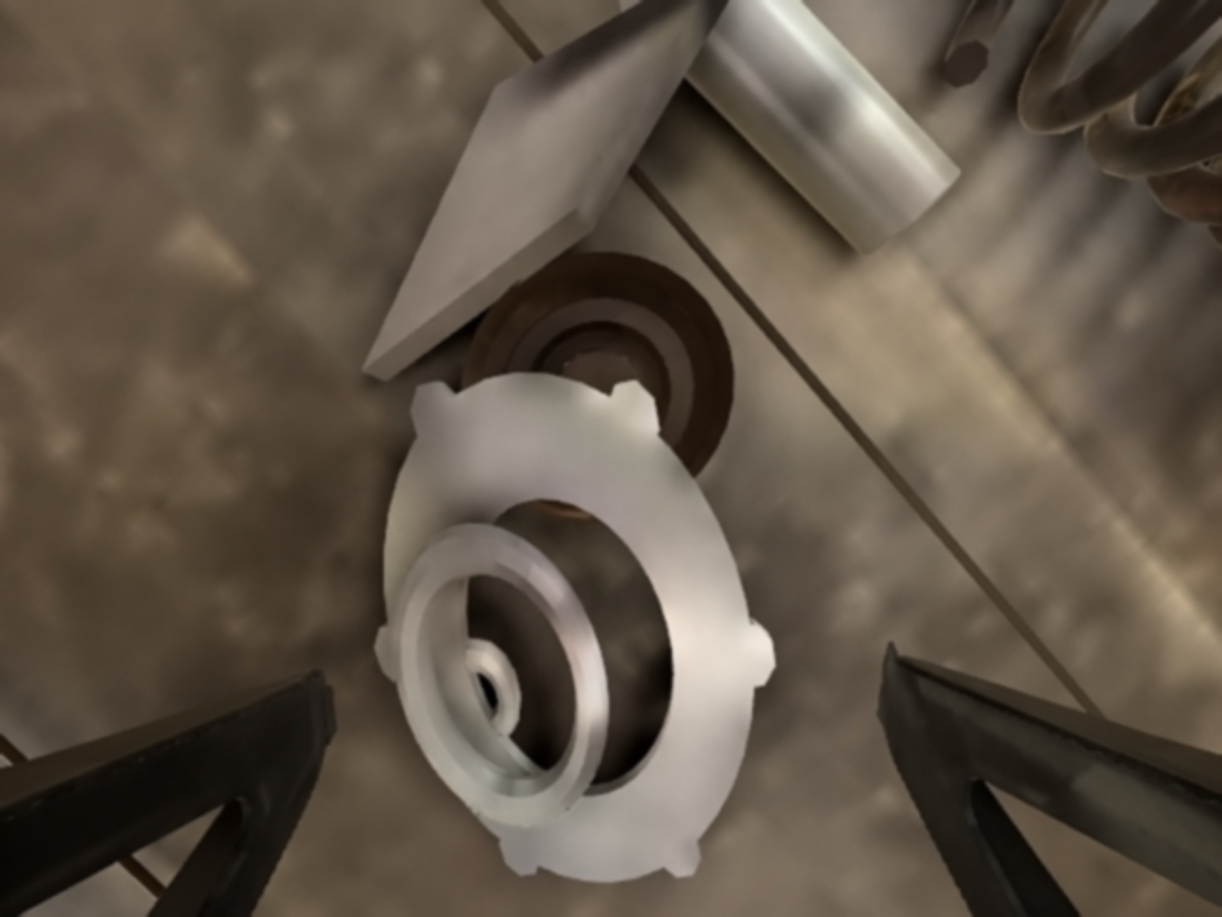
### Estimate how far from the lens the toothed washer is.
3.7 inches

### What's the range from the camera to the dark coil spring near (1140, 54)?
2.6 inches

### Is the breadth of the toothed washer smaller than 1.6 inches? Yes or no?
no

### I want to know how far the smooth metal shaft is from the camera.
3.3 inches

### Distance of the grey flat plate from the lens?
3.2 inches

